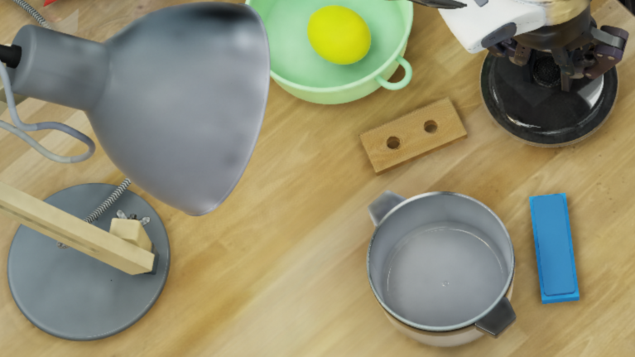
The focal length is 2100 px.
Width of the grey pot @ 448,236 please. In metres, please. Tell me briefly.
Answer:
Width-wise, the grey pot @ 448,236 comes in at 0.13 meters.
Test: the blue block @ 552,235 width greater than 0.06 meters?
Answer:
nope
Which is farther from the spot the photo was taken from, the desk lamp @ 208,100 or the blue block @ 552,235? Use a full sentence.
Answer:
From the camera's viewpoint, the farther of the desk lamp @ 208,100 and the blue block @ 552,235 is the blue block.
